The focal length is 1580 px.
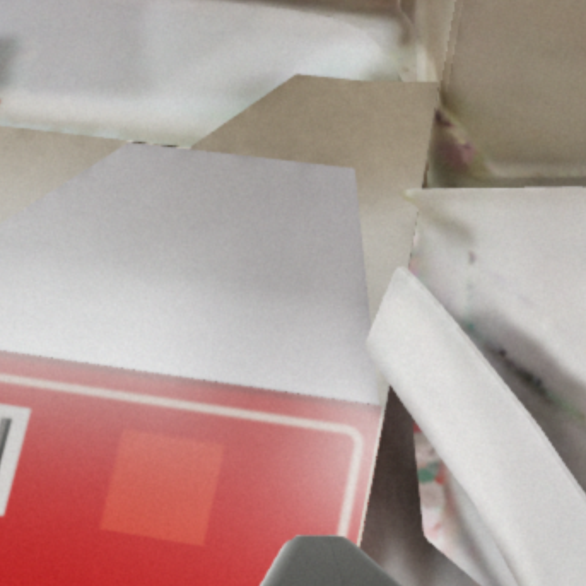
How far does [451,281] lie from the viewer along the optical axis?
0.248 meters

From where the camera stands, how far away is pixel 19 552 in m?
0.235

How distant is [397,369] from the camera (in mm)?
227

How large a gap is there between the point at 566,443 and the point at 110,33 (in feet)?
0.402

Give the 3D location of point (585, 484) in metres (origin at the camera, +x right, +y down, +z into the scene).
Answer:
(0.044, 0.029, 0.238)

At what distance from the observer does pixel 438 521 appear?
0.805ft

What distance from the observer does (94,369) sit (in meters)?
0.246

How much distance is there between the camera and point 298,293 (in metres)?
0.248

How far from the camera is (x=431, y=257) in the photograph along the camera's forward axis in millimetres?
250

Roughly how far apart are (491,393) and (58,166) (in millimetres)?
87

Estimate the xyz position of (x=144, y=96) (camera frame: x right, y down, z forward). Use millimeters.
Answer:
(-28, -36, 296)

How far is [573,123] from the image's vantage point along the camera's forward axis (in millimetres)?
254

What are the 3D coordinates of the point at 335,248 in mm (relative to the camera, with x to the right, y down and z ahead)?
(7, -7, 251)

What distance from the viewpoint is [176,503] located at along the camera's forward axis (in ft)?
0.773
